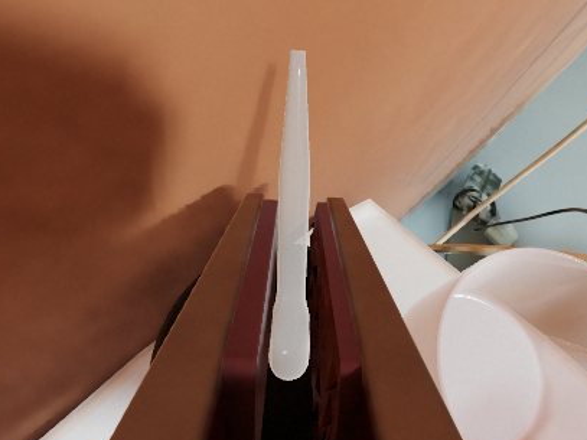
claw alignment to the translucent plastic cup at (547,427):
Right: 92mm, then down: 89mm
fingertip advance needed to reach the translucent plastic cup at (547,427):
22mm
